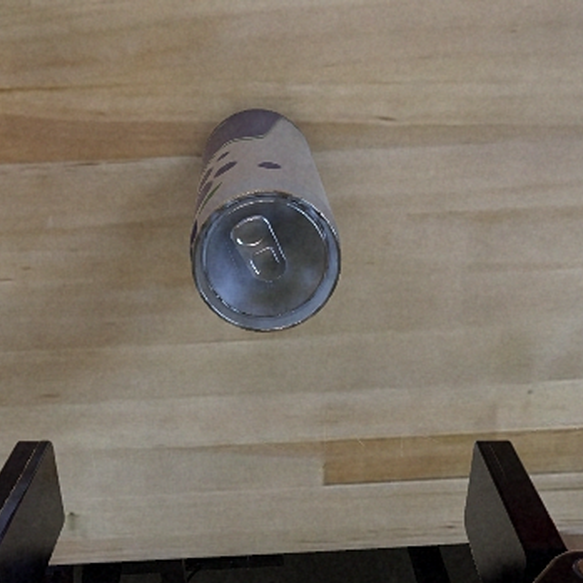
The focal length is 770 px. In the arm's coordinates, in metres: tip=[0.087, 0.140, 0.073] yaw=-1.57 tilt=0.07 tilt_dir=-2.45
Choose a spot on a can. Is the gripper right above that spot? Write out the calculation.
Can: pixel (259, 243)
Where the gripper would land: (254, 273)
Offset right in the image ≈ 0.002 m
Offset up in the image ≈ 0.011 m
Image right, in the arm's axes = (cos(yaw), sin(yaw)) = (cos(-1.57), sin(-1.57)) = (0.001, -1.000)
Image up, in the arm's axes = (-sin(yaw), cos(yaw)) = (1.000, 0.001)
Move = offset right · image right + offset up · image up = 0.002 · (0.001, -1.000) + 0.011 · (1.000, 0.001) = (0.011, -0.002) m
New position = tip + move = (0.087, 0.140) + (0.011, -0.002) = (0.098, 0.138) m
Length of the move = √(0.011² + (-0.002)²) = 0.011 m
Lined up (within 0.02 m)? 0.011 < 0.02, so yes
